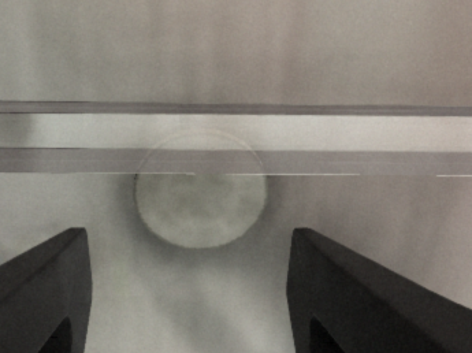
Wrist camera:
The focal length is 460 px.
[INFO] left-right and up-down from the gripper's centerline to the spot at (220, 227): 6 mm to the right, 2 mm up.
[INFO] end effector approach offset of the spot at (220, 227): 6 mm.
